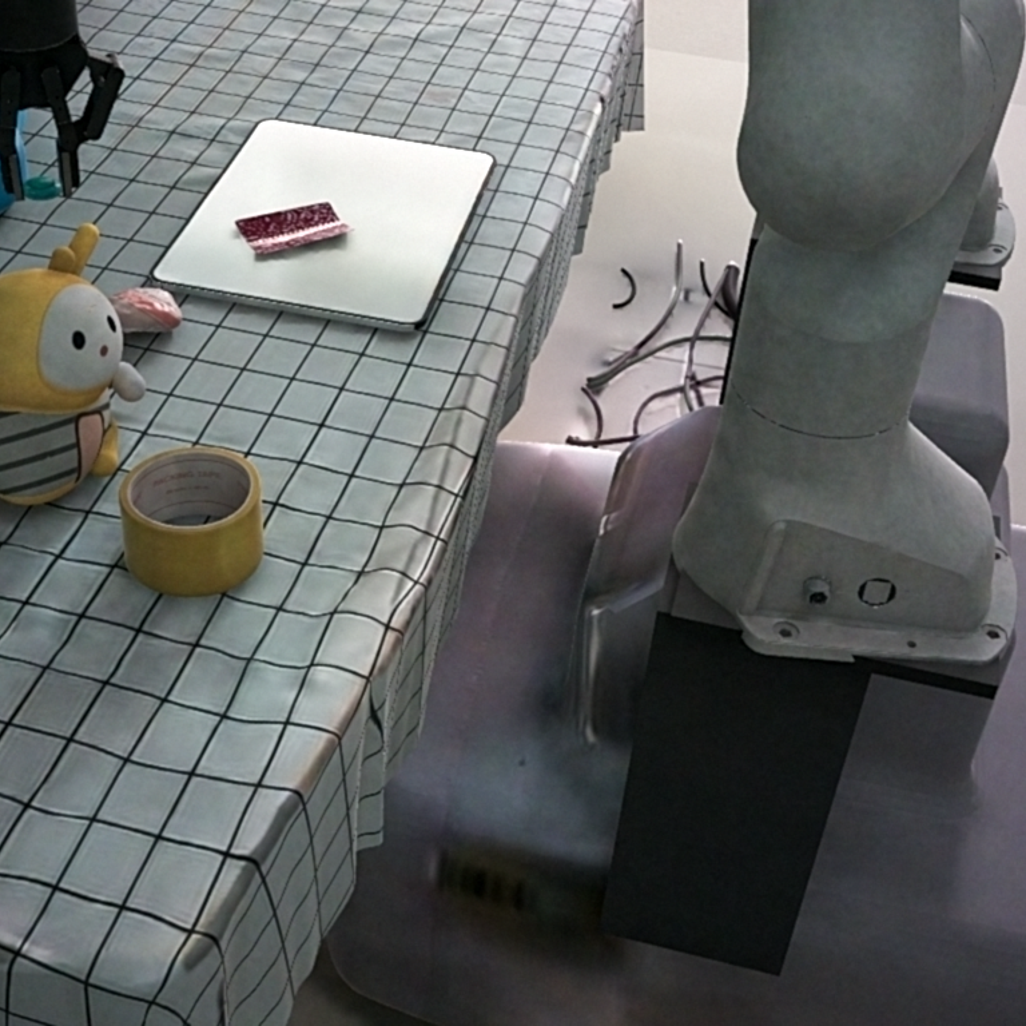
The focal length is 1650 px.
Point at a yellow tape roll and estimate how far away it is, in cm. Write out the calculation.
Location: (146, 541)
Edges: (121, 526), (263, 517)
Size in pixels = √((263 - 121)² + (526 - 517)²) = 142 px
Real size ≈ 8.7 cm
Depth = focal length · real size / size in pixels = 1650 · 8.7 / 142 = 101.1 cm
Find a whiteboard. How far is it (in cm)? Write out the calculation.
Location: (339, 281)
Edges: (200, 199), (460, 244)
Size in pixels = √((460 - 200)² + (244 - 199)²) = 264 px
Real size ≈ 22.8 cm
Depth = focal length · real size / size in pixels = 1650 · 22.8 / 264 = 142.5 cm
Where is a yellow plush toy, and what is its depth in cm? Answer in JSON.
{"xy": [38, 330], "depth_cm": 100.9}
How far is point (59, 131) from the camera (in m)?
1.184
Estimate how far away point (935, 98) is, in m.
0.790
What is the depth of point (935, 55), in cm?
79.1
